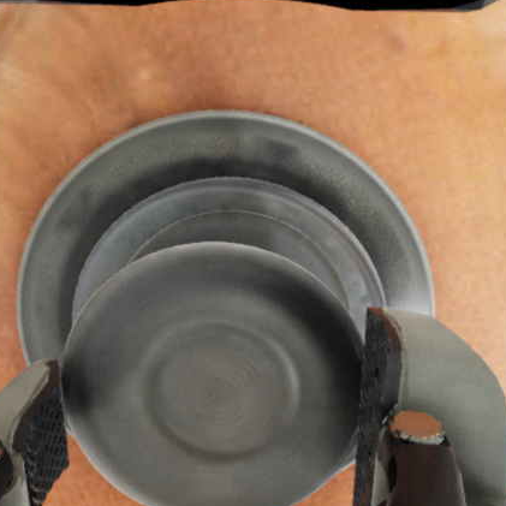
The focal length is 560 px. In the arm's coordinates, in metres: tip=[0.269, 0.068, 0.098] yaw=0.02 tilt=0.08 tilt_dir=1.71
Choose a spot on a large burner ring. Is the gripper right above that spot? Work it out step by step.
Large burner ring: pixel (232, 150)
Going straight down, the gripper lands at: (225, 322)
Error right in the picture: about 0.002 m
Error up in the picture: about 0.051 m
Picture right, in the arm's axes = (cos(yaw), sin(yaw)) = (cos(0.02), sin(0.02)) = (1.000, 0.020)
Picture up, in the arm's axes = (-sin(yaw), cos(yaw)) = (-0.020, 1.000)
Move = error right * picture right + error up * picture up = 0.002 * (1.000, 0.020) + 0.051 * (-0.020, 1.000) = (0.001, 0.051) m
Target = tip + move = (0.269, 0.068) + (0.001, 0.051) = (0.270, 0.119) m
Length of the move = sqrt(0.001^2 + 0.051^2) = 0.051 m
Lined up (within 0.02 m)? 0.051 >= 0.02, so no
